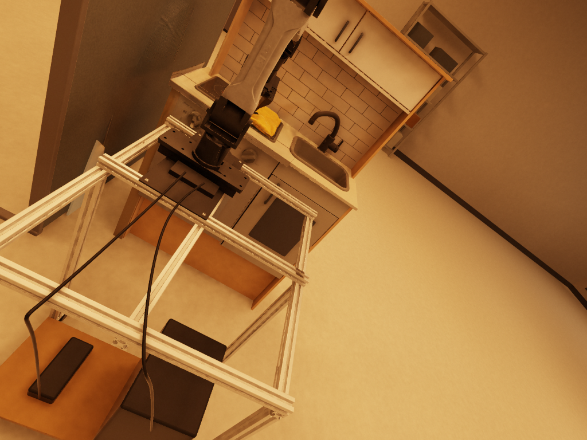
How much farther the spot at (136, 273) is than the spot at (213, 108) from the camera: 542 millimeters.
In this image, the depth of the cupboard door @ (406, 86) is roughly 953 millimeters.
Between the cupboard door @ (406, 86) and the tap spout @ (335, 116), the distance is 234 millimeters.
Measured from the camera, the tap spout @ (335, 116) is 1022 millimeters away.
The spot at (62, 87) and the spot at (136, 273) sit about 661 millimeters from each other.
